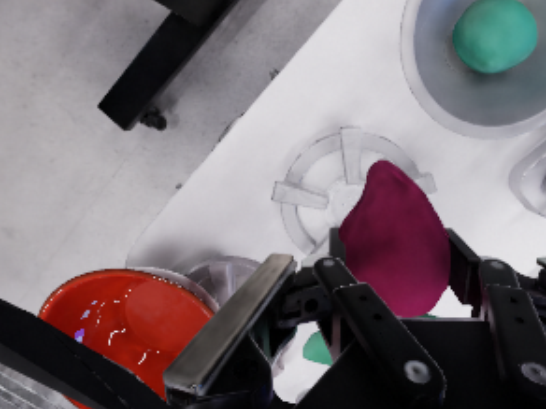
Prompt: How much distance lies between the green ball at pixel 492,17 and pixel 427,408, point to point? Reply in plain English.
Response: approx 11.0 inches

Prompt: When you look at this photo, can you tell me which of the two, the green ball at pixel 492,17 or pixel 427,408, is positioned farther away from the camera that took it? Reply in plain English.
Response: The green ball at pixel 492,17.

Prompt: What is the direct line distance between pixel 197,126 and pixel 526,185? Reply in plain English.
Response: Straight line: 25.6 inches.

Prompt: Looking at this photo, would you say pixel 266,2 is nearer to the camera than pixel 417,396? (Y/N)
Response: N

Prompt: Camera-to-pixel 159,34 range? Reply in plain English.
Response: Roughly 23.9 inches.

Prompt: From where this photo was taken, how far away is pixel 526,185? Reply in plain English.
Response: Around 8.9 inches.

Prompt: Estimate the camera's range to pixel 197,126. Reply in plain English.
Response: Its depth is about 28.9 inches.

